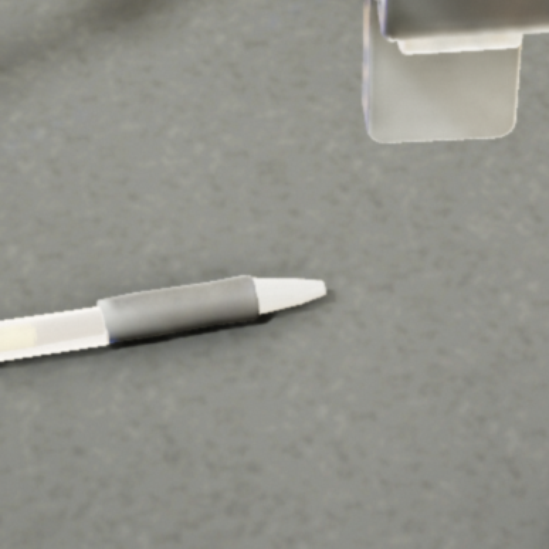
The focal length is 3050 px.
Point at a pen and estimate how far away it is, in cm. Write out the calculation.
Location: (143, 319)
Endpoints: (157, 289), (164, 334)
Size in pixels = √((164 − 157)² + (334 − 289)²) = 46 px
Real size ≈ 1.1 cm
Distance = focal length × real size ÷ size in pixels = 3050 × 1.1 ÷ 46 = 72.9 cm
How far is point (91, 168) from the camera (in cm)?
79.6
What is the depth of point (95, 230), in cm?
78.1
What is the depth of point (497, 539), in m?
0.72
